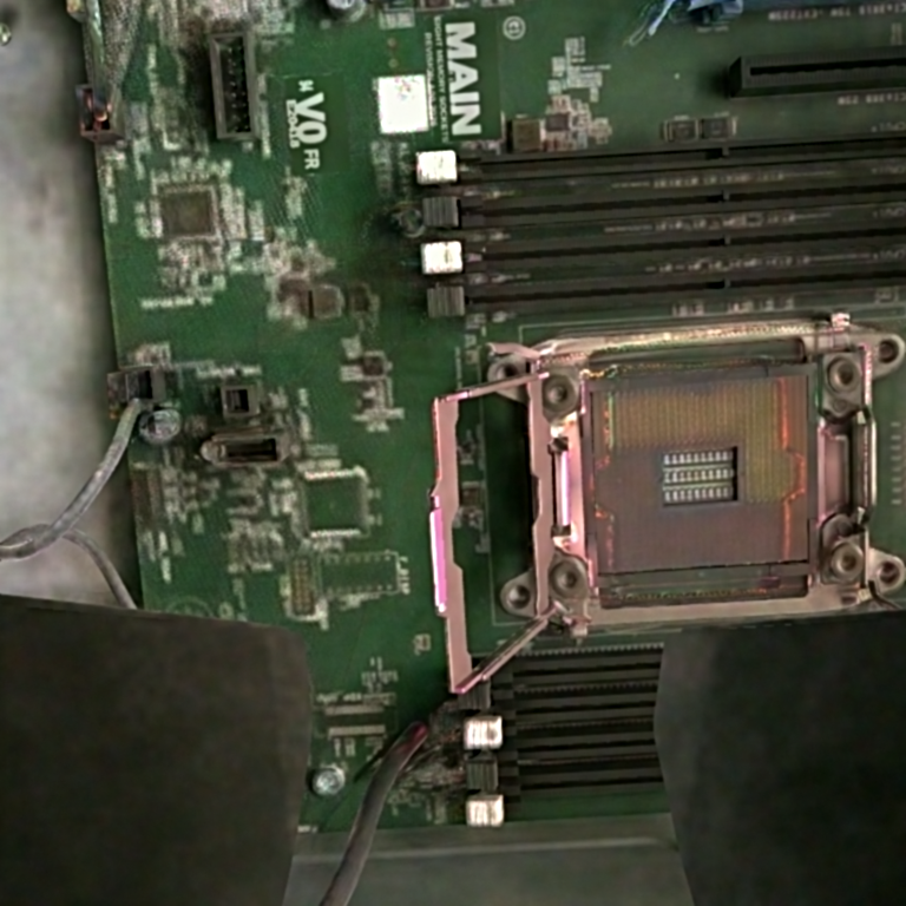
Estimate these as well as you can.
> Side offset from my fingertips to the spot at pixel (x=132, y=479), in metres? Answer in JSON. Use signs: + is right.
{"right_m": -0.084}
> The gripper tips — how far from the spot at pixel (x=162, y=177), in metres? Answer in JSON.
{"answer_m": 0.198}
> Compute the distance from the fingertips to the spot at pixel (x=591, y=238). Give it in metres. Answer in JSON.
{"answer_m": 0.176}
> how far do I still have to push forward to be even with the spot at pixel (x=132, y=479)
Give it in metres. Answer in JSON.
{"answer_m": 0.154}
